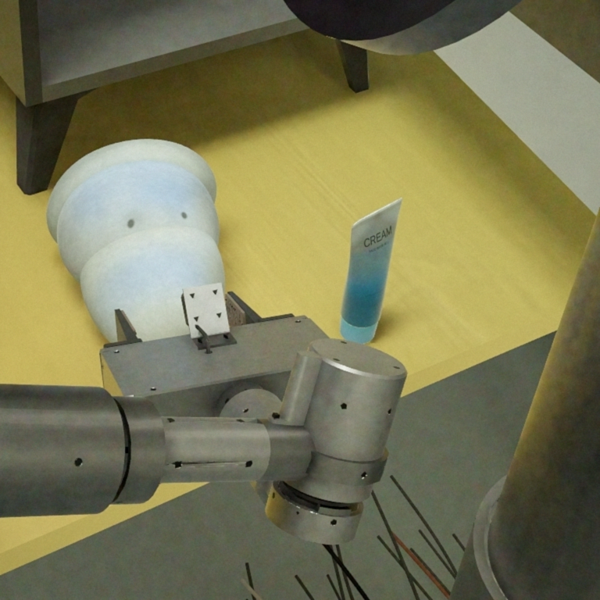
Can you measure the spot at (166, 173) to the blue white cream tube located at (380, 229)?
Options: 32.3 centimeters | 17.7 centimeters | 9.7 centimeters | 5.3 centimeters
17.7 centimeters
What's the z-distance of the blue white cream tube located at (380, 229) from the camera?
Options: 68.0 centimeters | 96.2 centimeters
96.2 centimeters
How far away from the viewer does the spot at (162, 12) sit?
Options: 111.9 centimeters | 171.1 centimeters | 47.9 centimeters | 73.2 centimeters
111.9 centimeters
What is the depth value of the spot at (166, 173)?
Options: 28.8 centimeters | 43.4 centimeters | 98.9 centimeters | 65.6 centimeters
98.9 centimeters
Any idea how far the spot at (85, 439) is from the spot at (386, 437)?
Options: 8.9 centimeters | 17.3 centimeters
17.3 centimeters
How far off is the spot at (473, 543) from whoever took this picture?
Options: 38.6 centimeters | 77.8 centimeters
77.8 centimeters
Does the spot at (206, 283) appear deeper in the image than the spot at (225, 477)?
Options: No | Yes
Yes
Find the real distance, not the image one, between the spot at (473, 543) and the spot at (162, 12).
Options: 58.3 centimeters | 29.6 centimeters
58.3 centimeters
